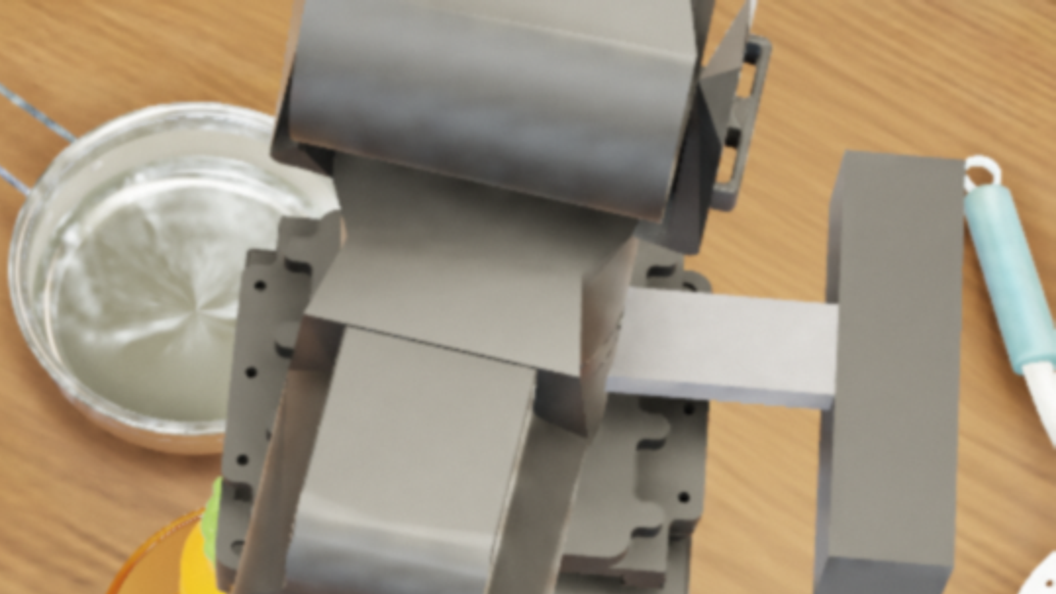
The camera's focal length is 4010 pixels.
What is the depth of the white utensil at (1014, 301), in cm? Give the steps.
Physical size ~ 1.4 cm
Edges: (993, 308), (1044, 293)
Size in pixels = sqrt((1044 - 993)**2 + (308 - 293)**2) = 53 px
Depth = focal length * physical size / size in pixels = 4010 * 1.4 / 53 = 105.9 cm
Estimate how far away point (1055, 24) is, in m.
1.112
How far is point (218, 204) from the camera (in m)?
1.078
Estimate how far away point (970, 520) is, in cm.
105.1
